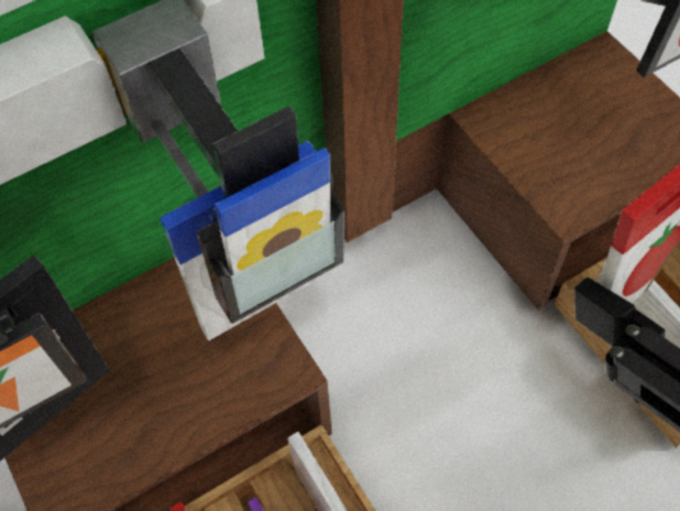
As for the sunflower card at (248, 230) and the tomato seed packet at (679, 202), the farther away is the tomato seed packet.
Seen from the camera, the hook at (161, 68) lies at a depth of 0.243 metres.
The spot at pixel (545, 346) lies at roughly 0.422 metres from the camera.
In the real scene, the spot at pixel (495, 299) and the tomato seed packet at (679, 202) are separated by 0.159 metres, point to point.
